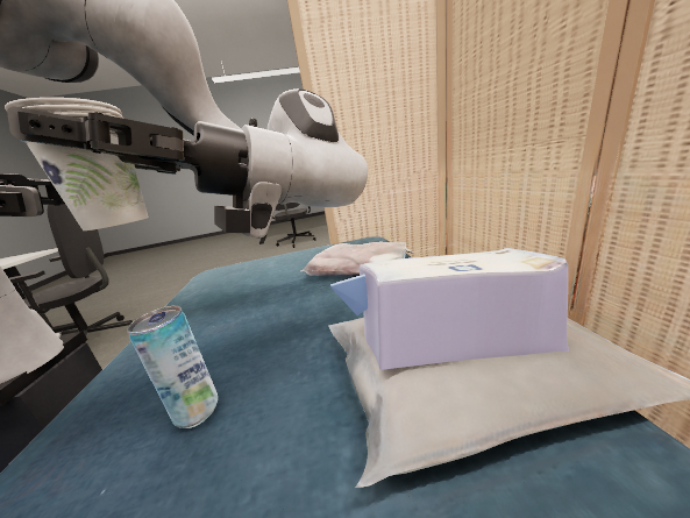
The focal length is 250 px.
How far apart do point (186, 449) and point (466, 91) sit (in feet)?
3.575

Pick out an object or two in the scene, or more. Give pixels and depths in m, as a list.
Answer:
- grey frosted bag (474, 396): 0.251 m
- white paper cups (86, 174): 0.200 m
- light blue drink can (193, 392): 0.299 m

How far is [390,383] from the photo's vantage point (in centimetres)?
27.0

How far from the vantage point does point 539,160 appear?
25.18 inches

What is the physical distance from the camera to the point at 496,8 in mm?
652

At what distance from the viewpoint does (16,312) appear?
436mm

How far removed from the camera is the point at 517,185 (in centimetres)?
71.4

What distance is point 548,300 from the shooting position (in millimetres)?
270

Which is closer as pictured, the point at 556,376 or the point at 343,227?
the point at 556,376

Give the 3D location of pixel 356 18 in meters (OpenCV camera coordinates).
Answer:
(0.035, -0.775, 0.773)

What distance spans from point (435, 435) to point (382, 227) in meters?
0.843

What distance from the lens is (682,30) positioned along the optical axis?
1.281 ft

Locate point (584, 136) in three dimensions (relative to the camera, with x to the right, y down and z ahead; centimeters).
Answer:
(50.5, -26.2, 53.9)

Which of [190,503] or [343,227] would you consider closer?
[190,503]

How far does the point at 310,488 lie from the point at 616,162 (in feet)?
2.405

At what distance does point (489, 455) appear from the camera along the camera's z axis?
0.245 m

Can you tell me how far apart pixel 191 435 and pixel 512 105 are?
3.159 ft

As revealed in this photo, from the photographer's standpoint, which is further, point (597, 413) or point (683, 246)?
point (683, 246)
